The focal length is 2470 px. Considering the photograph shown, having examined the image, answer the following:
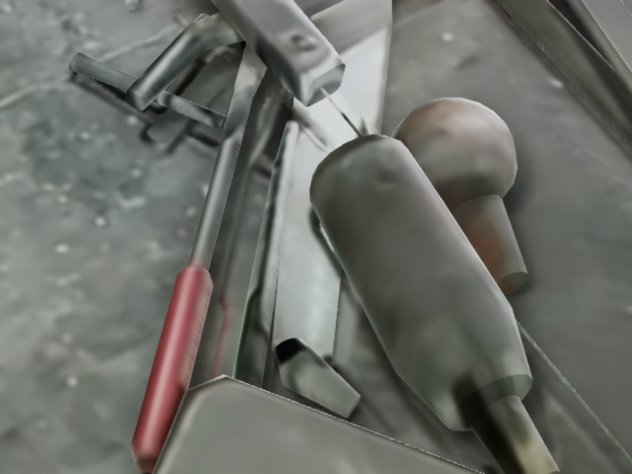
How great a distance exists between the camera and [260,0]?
509 mm

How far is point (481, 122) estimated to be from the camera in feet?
1.653

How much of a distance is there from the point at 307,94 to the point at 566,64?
0.061 meters

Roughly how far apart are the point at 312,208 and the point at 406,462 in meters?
0.070

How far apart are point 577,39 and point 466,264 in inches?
3.01

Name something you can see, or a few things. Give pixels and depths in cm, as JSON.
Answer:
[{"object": "red handled file", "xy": [162, 390], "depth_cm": 46.9}]

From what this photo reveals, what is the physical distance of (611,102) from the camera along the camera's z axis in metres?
0.524

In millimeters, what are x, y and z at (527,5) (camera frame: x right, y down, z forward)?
(46, -50, 535)

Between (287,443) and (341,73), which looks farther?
(341,73)

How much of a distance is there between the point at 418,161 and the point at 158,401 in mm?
76

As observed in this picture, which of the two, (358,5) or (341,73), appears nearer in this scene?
(341,73)

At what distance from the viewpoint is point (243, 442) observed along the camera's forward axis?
458 mm

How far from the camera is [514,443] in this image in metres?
0.468

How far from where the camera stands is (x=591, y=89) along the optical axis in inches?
20.69

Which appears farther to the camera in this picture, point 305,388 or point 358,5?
point 358,5

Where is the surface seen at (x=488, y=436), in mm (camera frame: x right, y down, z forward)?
(33, 38, 470)

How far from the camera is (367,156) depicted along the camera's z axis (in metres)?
0.489

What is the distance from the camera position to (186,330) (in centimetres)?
47.8
